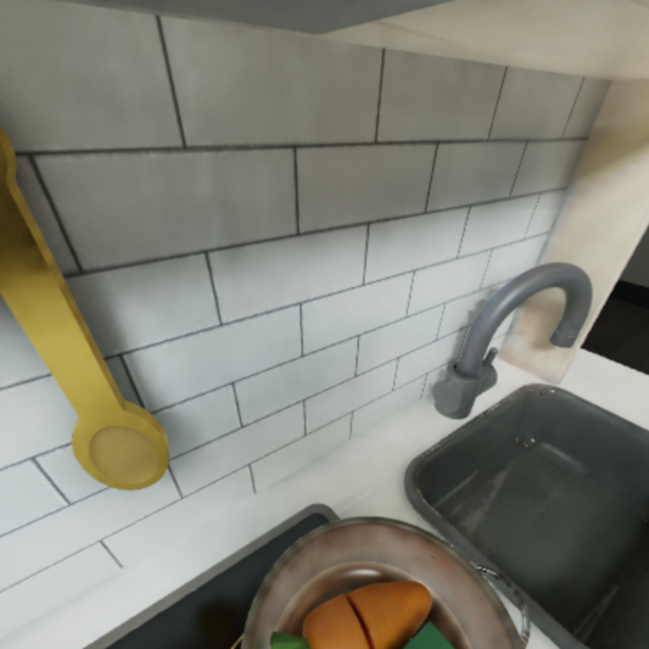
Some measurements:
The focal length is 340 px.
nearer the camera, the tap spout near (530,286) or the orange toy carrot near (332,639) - The orange toy carrot.
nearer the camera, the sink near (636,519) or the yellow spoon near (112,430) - The yellow spoon.
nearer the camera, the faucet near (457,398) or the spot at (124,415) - The spot at (124,415).
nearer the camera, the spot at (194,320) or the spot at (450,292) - The spot at (194,320).
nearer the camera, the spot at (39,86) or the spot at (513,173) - The spot at (39,86).
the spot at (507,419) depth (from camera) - 0.344m.
